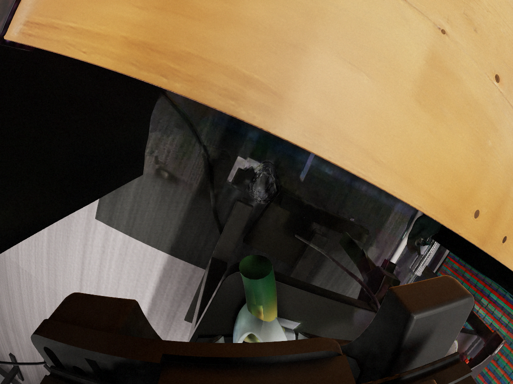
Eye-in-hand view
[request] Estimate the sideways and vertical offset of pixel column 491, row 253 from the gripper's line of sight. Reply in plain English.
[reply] About 10.1 inches to the right and 0.2 inches up.
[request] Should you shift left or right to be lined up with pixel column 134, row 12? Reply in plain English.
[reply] left
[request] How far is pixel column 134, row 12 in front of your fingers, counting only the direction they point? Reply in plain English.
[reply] Roughly 2.3 inches.
